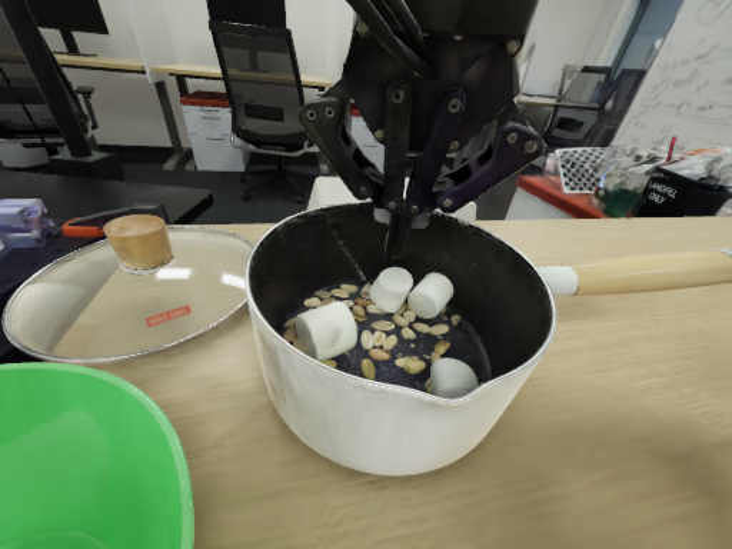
From where the picture was taken, the surface at (596,160) is about 104.1cm away.
Along the camera's viewing axis, the marshmallow at (389,293) is 22.3cm out.
The photo places the glass pot lid at (90,305) at a depth of 19.3cm.
A straight line from the surface at (339,97) to the marshmallow at (389,293) would be 13.2cm long.
In this image, the depth of the surface at (318,425) is roughly 12.9cm.
Of the surface at (508,316) and the surface at (339,97), the one with the larger depth is the surface at (508,316).
The Euclidean distance from the surface at (306,250) to the glass pot lid at (90,305) measures 14.4cm.
